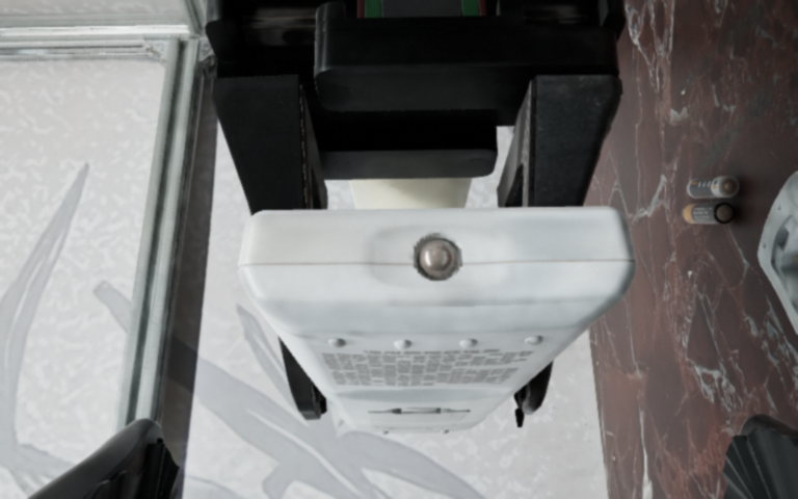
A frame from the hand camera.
Operator: Does pointing the jaws straight at point column 354, row 69 require an upward or a downward shift in the gripper camera image? Answer in a sentence.
Robot: In the wrist camera image, pointing straight at point column 354, row 69 requires the gripper to move up.
Operator: closest to fingertips? the battery at column 724, row 210 / point column 313, row 180
Answer in a sentence.
Robot: Comparing distances from the fingertips to the battery at column 724, row 210 and to point column 313, row 180, the shorter one belongs to point column 313, row 180.
Operator: Along the gripper's forward direction, how far do the fingertips have left to point column 480, row 105? Round it. Answer in a sentence.
Robot: In the gripper's forward direction, the gap from the tips to point column 480, row 105 measures 12 centimetres.
Operator: So how far away from us is point column 354, row 69 in this picture? Round it. Answer in a sentence.
Robot: The z-distance from the camera to point column 354, row 69 is 19 centimetres.
